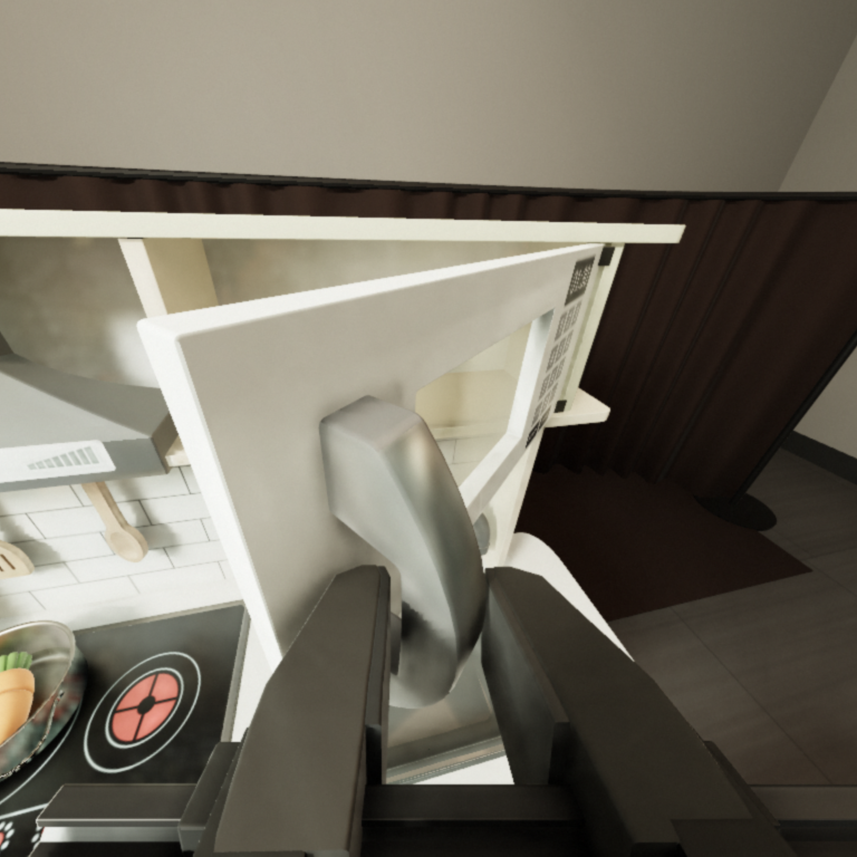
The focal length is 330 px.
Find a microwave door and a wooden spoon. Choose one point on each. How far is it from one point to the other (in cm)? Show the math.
Microwave door: pixel (433, 417), depth ≈ 11.4 cm
Wooden spoon: pixel (132, 547), depth ≈ 34.5 cm
Gap across the image ≈ 31.7 cm
Depth gap = 34.5 − 11.4 = 23.1 cm
Straight-line distance = √(gap across the image² + depth gap²) = √(31.7² + 23.1²) = 39.2 cm
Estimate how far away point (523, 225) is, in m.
0.194
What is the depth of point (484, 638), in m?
0.071
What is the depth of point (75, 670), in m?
0.308
